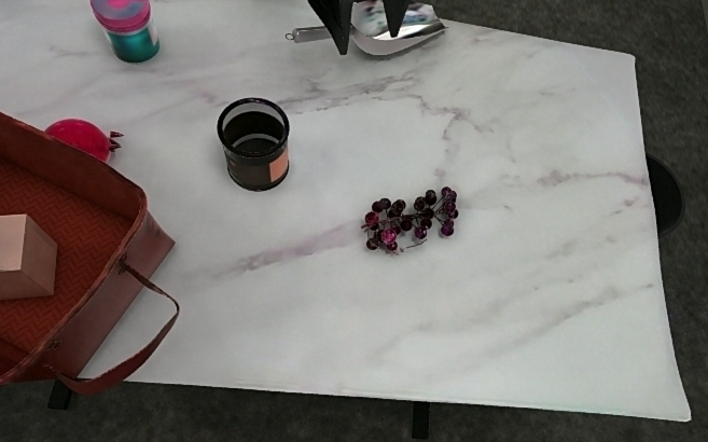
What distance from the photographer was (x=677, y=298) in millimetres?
1602

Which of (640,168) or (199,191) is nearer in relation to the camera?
(199,191)

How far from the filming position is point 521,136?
0.91 m

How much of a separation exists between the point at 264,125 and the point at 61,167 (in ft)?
0.83

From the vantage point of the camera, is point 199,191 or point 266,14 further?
point 266,14

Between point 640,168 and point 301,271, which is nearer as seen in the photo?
point 301,271

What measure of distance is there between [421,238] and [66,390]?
989mm

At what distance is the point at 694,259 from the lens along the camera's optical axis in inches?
65.25

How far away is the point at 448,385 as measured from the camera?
74.6 centimetres

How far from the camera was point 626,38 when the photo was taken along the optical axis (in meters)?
2.00

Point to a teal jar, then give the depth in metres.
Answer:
(136, 37), 0.860 metres

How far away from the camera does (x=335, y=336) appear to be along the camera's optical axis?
76.2 cm

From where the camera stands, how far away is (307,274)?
794 millimetres

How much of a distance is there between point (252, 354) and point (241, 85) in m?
0.41

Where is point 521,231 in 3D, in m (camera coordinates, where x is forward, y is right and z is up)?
(0.845, 0.246, -0.015)

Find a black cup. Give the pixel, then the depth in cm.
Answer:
(247,123), 82.7 cm

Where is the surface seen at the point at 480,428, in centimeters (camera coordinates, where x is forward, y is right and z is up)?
(142.0, 31.1, -51.1)

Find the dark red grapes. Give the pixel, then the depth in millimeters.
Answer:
(375, 221), 791 millimeters

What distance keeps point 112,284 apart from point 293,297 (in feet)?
0.73

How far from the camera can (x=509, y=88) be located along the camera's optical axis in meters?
0.95
